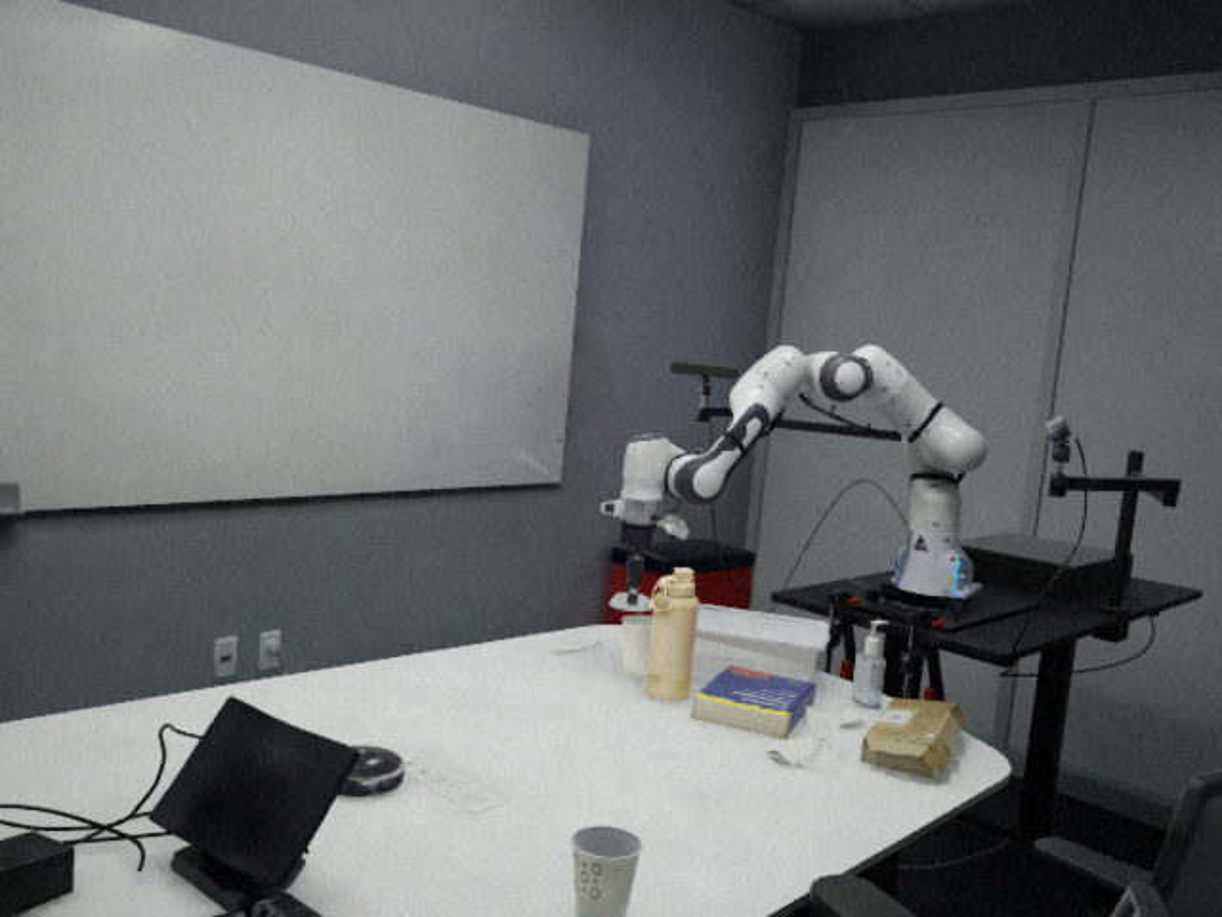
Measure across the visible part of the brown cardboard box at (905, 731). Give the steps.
True size ≈ 14.7 cm
Opposite edges: (873, 724), (956, 744)
Size in pixels = √((956 - 873)² + (744 - 724)²) = 85 px
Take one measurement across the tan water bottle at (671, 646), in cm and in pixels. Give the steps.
True size ≈ 21.1 cm
Opposite edges: (666, 701), (676, 596)
Size in pixels = √((676 - 666)² + (701 - 596)²) = 105 px
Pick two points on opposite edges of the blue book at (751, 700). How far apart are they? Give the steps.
True size ≈ 20.9 cm
Opposite edges: (700, 690), (805, 712)
Size in pixels = √((805 - 700)² + (712 - 690)²) = 107 px
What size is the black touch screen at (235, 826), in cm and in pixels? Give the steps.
True size ≈ 22.4 cm
Opposite edges: (195, 887), (301, 729)
Size in pixels = √((301 - 195)² + (887 - 729)²) = 190 px
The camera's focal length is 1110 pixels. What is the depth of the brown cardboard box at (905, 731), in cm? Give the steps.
Depth = focal length × true size / size in pixels = 1110 × 14.7 / 85 = 192.0 cm
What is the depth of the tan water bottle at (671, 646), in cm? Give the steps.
Depth = focal length × true size / size in pixels = 1110 × 21.1 / 105 = 223.1 cm
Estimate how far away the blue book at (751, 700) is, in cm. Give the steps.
Depth = focal length × true size / size in pixels = 1110 × 20.9 / 107 = 216.8 cm
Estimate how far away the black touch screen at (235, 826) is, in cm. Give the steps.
Depth = focal length × true size / size in pixels = 1110 × 22.4 / 190 = 130.9 cm
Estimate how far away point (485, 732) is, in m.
1.968
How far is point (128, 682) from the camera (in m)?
2.969
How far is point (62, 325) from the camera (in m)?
2.696
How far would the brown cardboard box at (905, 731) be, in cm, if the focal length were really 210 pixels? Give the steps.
Depth = focal length × true size / size in pixels = 210 × 14.7 / 85 = 36.3 cm
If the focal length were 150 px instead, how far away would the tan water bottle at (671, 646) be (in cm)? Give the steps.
Depth = focal length × true size / size in pixels = 150 × 21.1 / 105 = 30.1 cm
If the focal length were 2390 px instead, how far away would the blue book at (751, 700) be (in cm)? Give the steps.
Depth = focal length × true size / size in pixels = 2390 × 20.9 / 107 = 466.8 cm
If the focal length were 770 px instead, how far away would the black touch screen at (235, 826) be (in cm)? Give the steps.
Depth = focal length × true size / size in pixels = 770 × 22.4 / 190 = 90.8 cm
